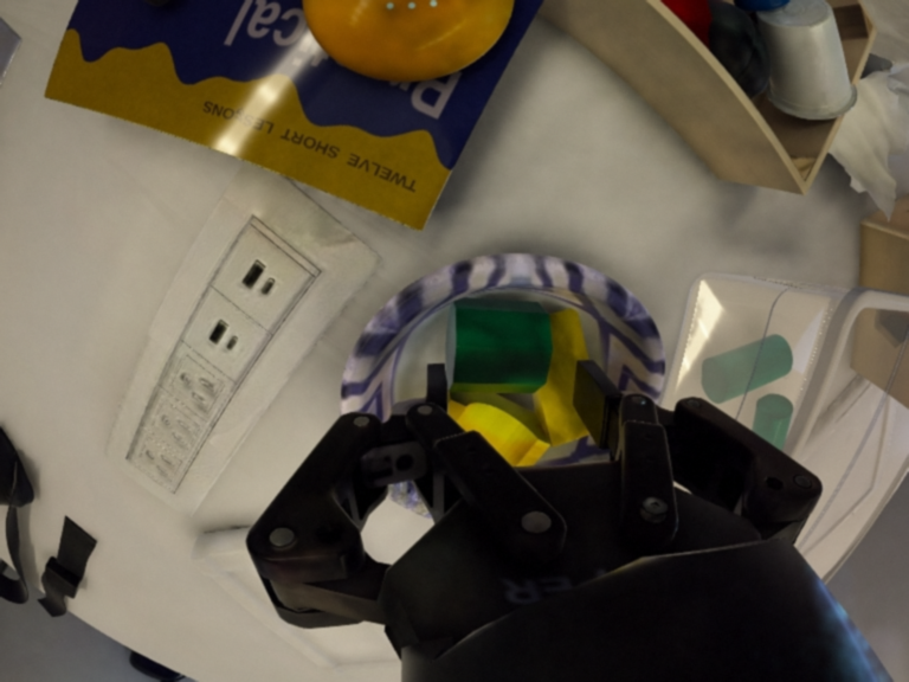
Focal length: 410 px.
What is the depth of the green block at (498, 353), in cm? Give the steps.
True span ≈ 4.0 cm
Opposite edges: (498, 299), (498, 393)
Span in pixels = 393 − 299 = 94 px
Distance = focal length × true span ÷ span in pixels = 410 × 4.0 ÷ 94 = 17.4 cm
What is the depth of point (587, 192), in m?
0.180
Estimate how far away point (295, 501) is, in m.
0.081
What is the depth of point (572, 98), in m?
0.161
